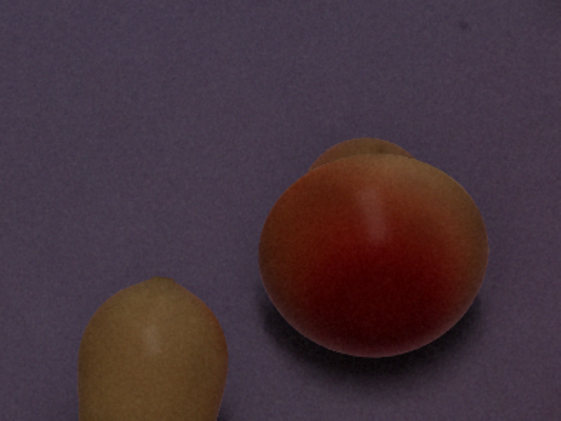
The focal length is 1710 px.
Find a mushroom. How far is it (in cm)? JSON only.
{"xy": [337, 251], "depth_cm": 48.5}
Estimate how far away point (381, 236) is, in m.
0.483
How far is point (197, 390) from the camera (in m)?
0.463
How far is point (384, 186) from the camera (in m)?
0.487
